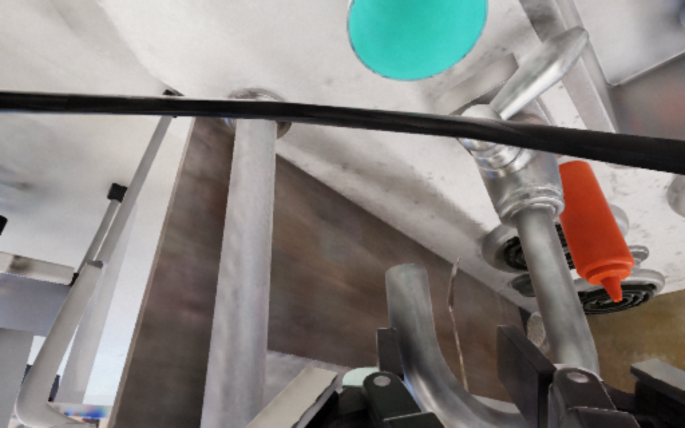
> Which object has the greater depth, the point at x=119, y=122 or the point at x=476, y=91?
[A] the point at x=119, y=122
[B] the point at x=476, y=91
A
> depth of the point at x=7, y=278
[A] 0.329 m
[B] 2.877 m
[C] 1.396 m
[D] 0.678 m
D
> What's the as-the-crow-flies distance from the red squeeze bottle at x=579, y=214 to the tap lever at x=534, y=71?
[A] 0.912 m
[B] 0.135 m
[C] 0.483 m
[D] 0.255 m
B
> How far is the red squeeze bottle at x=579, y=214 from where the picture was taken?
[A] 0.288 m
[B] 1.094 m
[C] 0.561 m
A
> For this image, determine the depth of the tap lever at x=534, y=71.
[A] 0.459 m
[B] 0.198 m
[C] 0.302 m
B
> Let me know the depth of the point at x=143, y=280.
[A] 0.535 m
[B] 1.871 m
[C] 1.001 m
B
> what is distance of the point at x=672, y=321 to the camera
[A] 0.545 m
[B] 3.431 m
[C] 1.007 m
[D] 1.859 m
A
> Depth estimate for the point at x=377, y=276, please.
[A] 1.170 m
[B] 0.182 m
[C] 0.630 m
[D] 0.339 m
D
